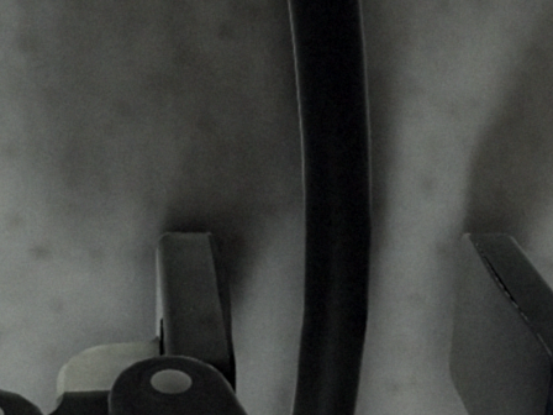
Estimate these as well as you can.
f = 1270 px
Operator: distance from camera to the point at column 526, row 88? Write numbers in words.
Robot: one hundred seventy-nine millimetres
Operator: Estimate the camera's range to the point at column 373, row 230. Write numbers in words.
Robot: one hundred eighty millimetres
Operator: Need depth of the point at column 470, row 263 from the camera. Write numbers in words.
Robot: one hundred sixty-eight millimetres
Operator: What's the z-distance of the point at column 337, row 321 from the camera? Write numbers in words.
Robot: one hundred fifty-eight millimetres
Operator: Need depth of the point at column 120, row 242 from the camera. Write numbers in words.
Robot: one hundred sixty-seven millimetres
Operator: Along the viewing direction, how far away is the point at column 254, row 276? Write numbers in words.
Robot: one hundred seventy-six millimetres
